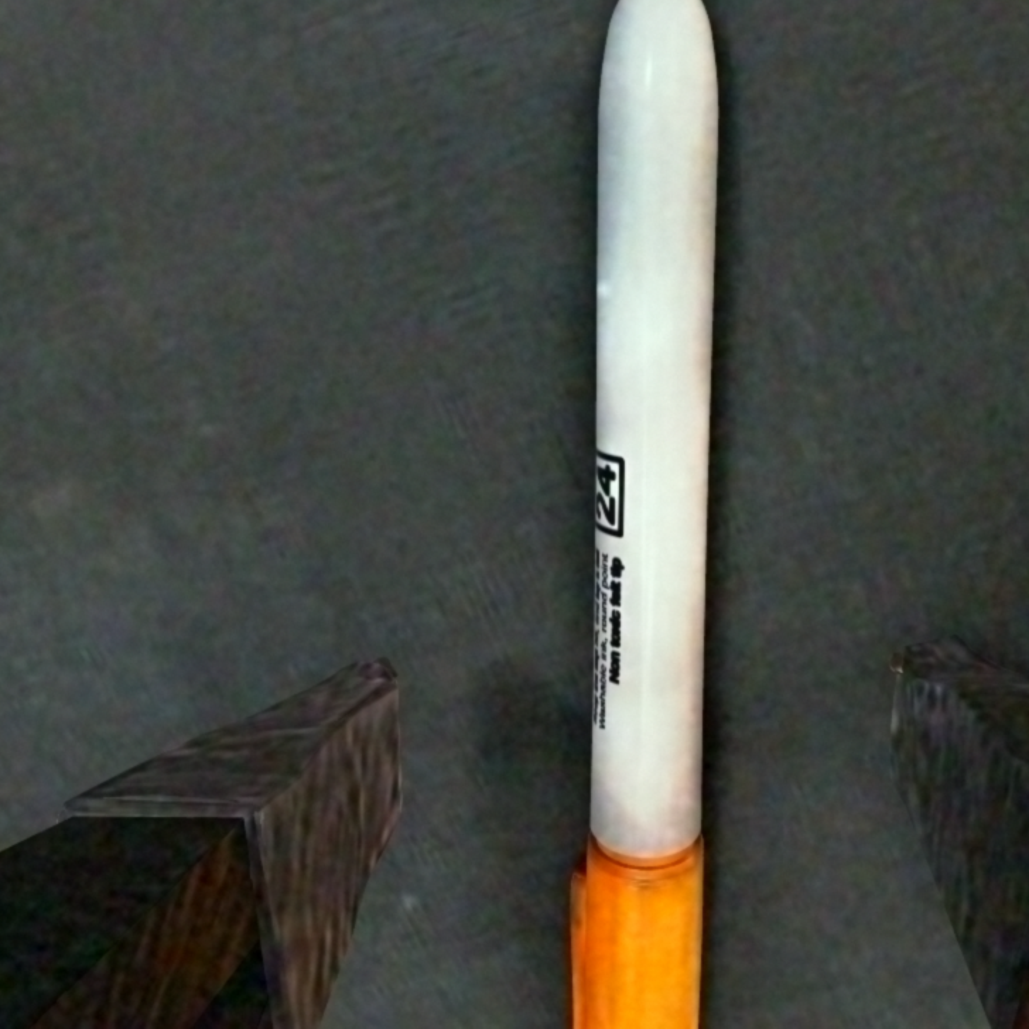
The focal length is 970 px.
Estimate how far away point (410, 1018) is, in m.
0.124
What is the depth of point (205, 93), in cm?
9.6
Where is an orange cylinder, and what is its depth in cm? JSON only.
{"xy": [615, 920], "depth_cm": 10.6}
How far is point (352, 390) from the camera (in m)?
0.104
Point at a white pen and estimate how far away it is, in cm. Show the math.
Pixel: (631, 810)
Endpoints: (596, 420), (709, 421)
Size in pixels = sqrt((709 - 596)^2 + (421 - 420)^2) = 113 px
Real size ≈ 1.1 cm
Distance = focal length * real size / size in pixels = 970 * 1.1 / 113 = 9.4 cm
